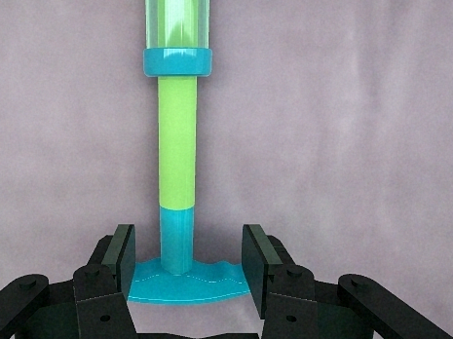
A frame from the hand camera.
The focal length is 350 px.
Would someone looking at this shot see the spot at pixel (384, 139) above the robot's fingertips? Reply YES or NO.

YES

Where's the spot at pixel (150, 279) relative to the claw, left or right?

left

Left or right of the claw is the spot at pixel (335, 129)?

right

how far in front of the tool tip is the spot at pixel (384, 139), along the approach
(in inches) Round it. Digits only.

2

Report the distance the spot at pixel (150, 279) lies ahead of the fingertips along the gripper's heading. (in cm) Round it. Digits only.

2

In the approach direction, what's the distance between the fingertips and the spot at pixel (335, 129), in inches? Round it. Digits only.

2

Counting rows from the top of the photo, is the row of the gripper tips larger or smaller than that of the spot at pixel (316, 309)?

smaller

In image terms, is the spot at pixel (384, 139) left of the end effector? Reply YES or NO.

NO

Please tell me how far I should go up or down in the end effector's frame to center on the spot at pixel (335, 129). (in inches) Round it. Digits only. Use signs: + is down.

-2

